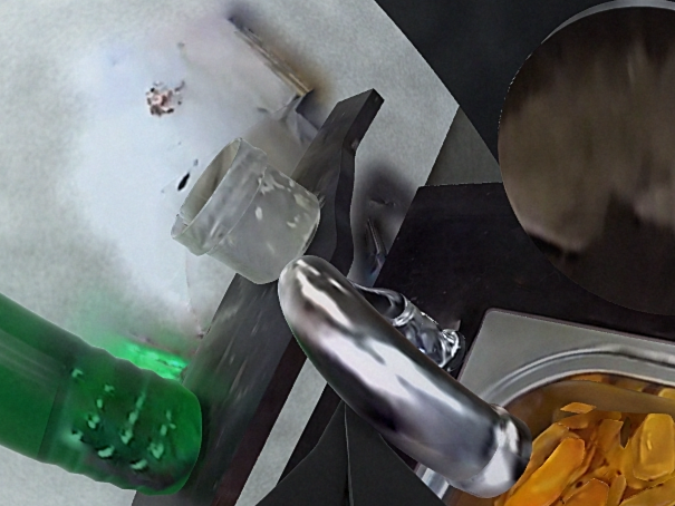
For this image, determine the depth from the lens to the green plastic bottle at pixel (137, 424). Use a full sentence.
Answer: Along the camera's viewing axis, the green plastic bottle at pixel (137, 424) is 187 millimeters out.
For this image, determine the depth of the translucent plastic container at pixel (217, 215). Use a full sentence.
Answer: Along the camera's viewing axis, the translucent plastic container at pixel (217, 215) is 215 millimeters out.
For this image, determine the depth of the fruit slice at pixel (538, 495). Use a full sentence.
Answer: Along the camera's viewing axis, the fruit slice at pixel (538, 495) is 253 millimeters out.
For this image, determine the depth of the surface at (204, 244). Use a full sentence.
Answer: Along the camera's viewing axis, the surface at (204, 244) is 225 millimeters out.
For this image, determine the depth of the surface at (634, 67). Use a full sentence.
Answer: Along the camera's viewing axis, the surface at (634, 67) is 113 millimeters out.
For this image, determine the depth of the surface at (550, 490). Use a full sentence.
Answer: Along the camera's viewing axis, the surface at (550, 490) is 248 millimeters out.
